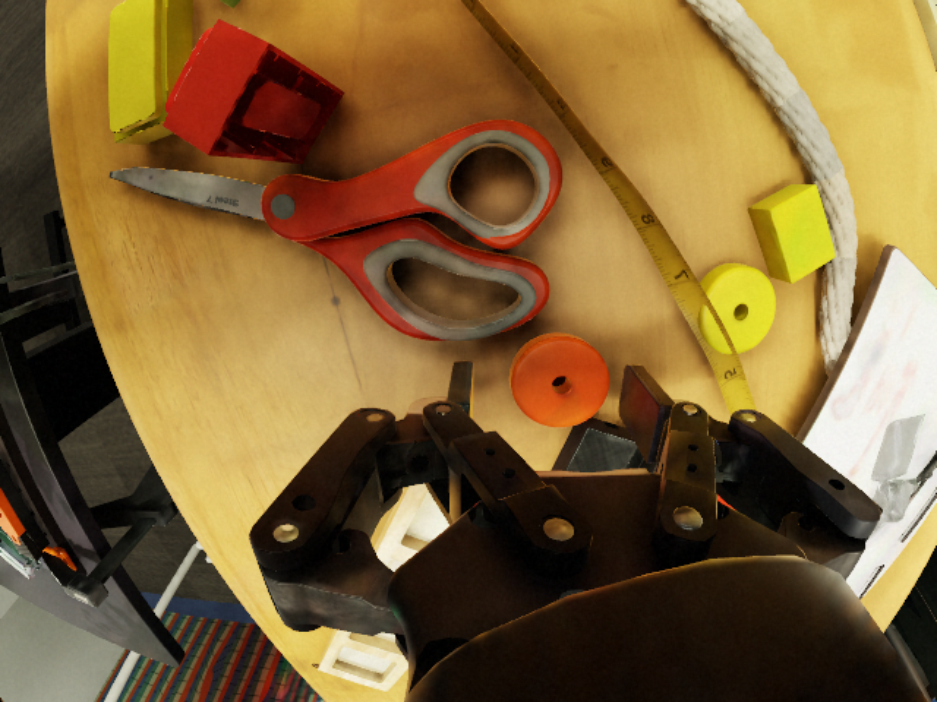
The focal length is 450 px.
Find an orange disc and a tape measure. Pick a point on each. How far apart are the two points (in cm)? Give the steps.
Orange disc: at (565, 359), depth: about 16.3 cm
Tape measure: at (627, 193), depth: about 14.4 cm
Offset across the image: about 6.2 cm
Depth offset = 16.3 - 14.4 = 1.9 cm
Distance = sqrt(offset across the image^2 + depth offset^2) = sqrt(6.2^2 + 1.9^2) = 6.5 cm
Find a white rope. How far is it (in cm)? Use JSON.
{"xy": [770, 85], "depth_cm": 12.0}
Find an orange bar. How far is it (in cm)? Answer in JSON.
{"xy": [15, 509], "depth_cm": 22.2}
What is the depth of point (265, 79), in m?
0.093
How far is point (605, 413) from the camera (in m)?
0.182
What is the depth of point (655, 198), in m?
0.150
